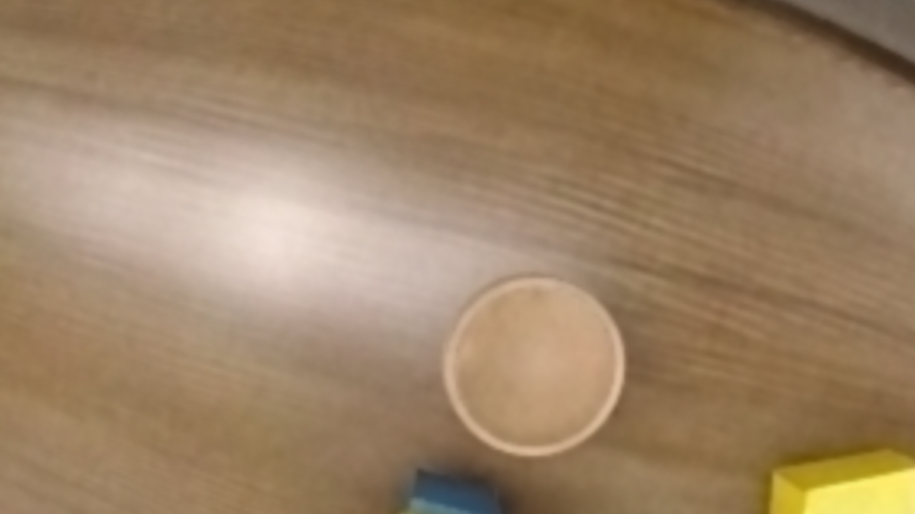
- the cup width (real) (cm): 5
- depth reading for the cup (cm): 20
